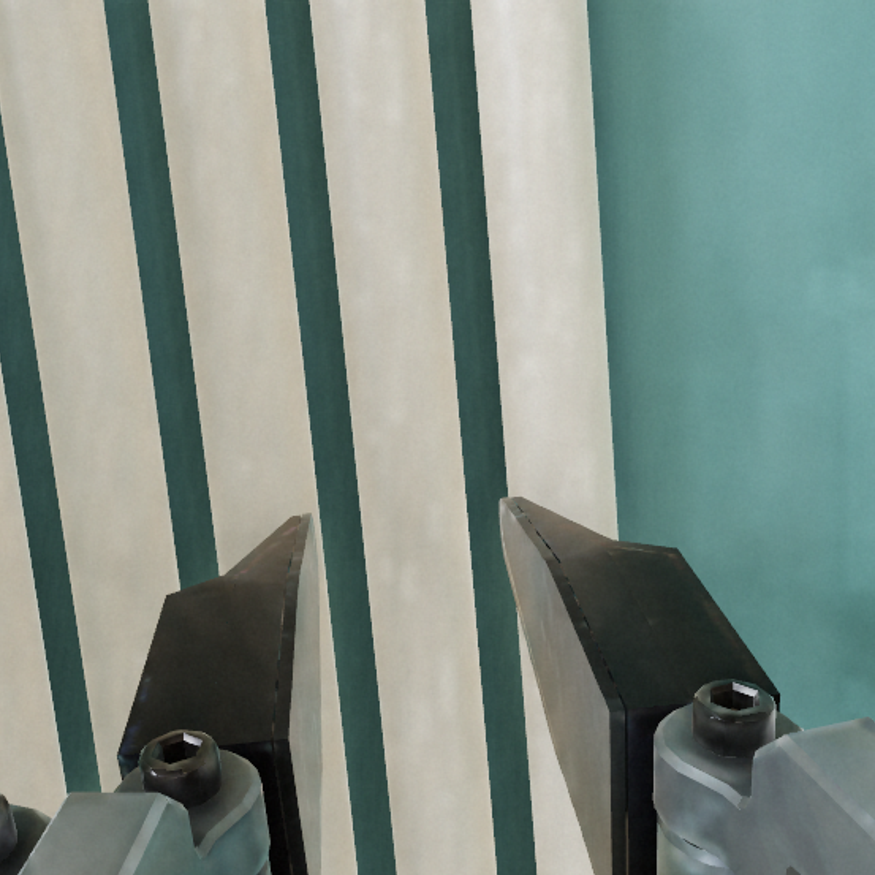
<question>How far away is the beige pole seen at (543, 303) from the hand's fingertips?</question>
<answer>0.038 metres</answer>
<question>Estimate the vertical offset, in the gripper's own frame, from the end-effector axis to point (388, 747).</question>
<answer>down: 0.042 metres</answer>
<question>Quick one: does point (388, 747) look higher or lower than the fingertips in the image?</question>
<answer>lower</answer>
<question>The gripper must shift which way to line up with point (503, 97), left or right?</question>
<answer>right</answer>
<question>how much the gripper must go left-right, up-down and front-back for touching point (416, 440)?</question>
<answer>right: 0.003 metres, up: 0.005 metres, forward: 0.020 metres</answer>
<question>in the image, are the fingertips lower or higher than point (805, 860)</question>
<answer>higher</answer>
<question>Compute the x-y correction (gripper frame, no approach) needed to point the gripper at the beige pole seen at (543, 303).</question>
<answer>right: 0.020 metres, up: 0.023 metres</answer>
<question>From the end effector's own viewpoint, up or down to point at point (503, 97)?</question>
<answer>up</answer>
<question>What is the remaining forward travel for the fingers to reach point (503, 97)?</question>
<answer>0.030 metres</answer>
